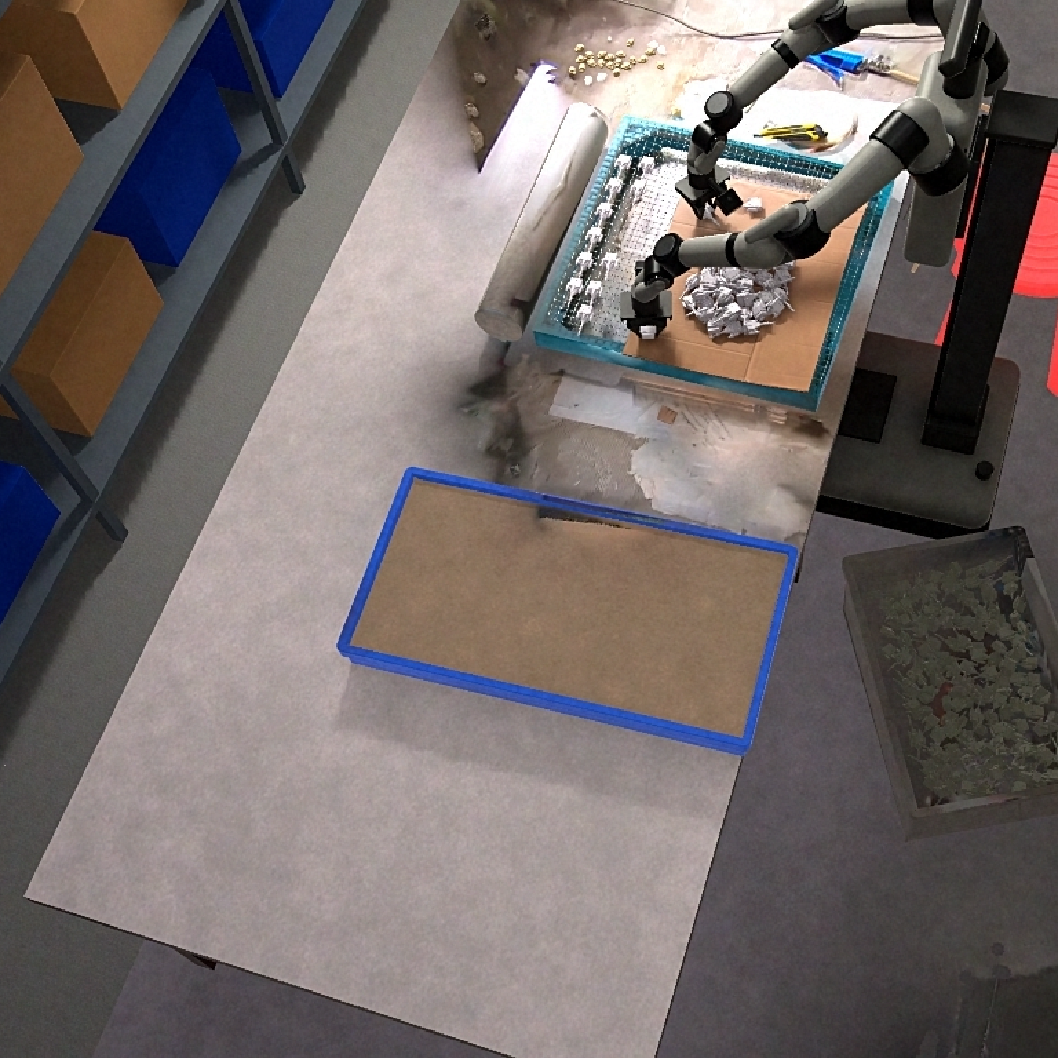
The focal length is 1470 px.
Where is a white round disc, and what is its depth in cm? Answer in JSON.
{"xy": [802, 105], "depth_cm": 333.1}
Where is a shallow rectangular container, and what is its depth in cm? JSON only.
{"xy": [493, 590], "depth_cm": 275.5}
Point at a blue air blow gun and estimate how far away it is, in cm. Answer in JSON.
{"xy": [831, 62], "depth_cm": 337.8}
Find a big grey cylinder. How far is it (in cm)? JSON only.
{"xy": [554, 203], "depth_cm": 314.1}
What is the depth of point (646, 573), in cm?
274.4
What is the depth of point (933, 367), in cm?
362.8
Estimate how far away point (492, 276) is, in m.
3.079
